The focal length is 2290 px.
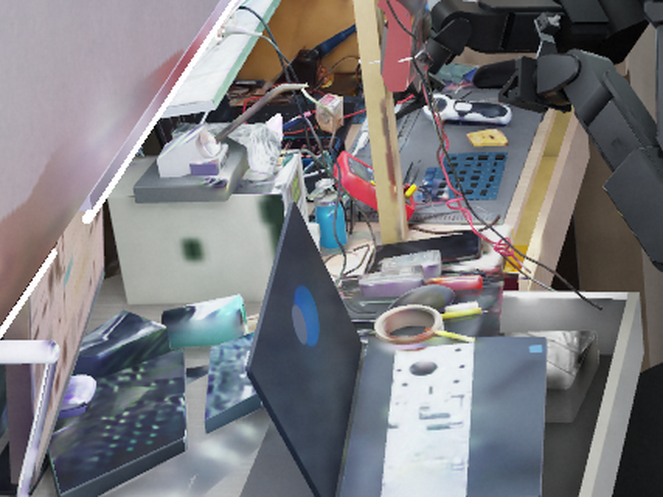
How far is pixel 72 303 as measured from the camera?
2.987 metres

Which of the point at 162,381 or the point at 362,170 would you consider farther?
the point at 362,170

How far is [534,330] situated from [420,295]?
0.191 metres

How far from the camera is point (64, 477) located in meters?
2.968

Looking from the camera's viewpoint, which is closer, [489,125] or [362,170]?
[362,170]

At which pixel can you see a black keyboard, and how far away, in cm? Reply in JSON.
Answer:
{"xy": [137, 434], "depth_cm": 304.8}

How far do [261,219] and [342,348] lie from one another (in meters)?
0.292

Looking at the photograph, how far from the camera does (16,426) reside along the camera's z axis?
9.038 ft

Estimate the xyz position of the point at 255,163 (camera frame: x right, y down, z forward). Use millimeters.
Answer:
(-108, -120, 3261)

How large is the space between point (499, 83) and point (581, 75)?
659mm

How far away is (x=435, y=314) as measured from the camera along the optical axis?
3.205m

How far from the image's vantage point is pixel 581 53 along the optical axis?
10.556ft

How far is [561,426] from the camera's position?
10.386 feet

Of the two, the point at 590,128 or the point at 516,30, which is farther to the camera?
the point at 516,30

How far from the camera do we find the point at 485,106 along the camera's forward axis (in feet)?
12.319

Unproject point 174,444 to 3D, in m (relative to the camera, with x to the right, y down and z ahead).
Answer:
(-0.207, 0.259, 3.023)

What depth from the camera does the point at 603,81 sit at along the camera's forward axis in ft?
10.456

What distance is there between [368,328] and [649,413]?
0.797 meters
